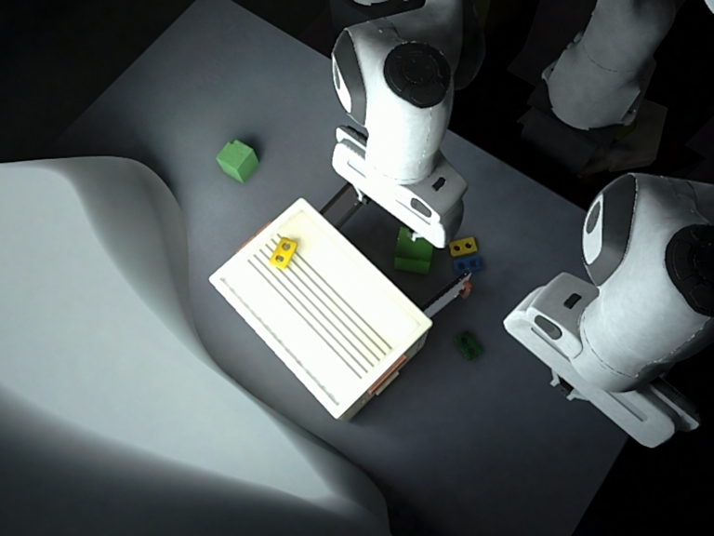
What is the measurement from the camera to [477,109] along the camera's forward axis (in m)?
1.62

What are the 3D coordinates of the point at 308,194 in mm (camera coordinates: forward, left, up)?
(982, 91, 137)

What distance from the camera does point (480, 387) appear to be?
2.808 feet

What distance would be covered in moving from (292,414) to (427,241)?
1.176 ft

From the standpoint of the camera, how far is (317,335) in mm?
734

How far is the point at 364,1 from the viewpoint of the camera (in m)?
1.08

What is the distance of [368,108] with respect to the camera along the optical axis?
1.904ft

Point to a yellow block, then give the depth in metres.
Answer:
(284,240), 0.764 metres

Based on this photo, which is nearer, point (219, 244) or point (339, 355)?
point (339, 355)

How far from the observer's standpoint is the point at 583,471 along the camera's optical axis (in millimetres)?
809

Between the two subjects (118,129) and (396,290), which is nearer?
(396,290)

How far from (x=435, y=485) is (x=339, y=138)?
539 mm

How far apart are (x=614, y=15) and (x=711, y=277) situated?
53.6 centimetres

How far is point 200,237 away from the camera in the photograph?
0.97 metres

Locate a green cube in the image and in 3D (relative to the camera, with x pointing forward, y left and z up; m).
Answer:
(245, 160), at (0.956, 0.201, 0.194)

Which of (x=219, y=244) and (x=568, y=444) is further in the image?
(x=219, y=244)

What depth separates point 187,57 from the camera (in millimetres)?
1095

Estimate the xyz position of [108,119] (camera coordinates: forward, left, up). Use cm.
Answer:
(105.8, 49.8, 29.7)
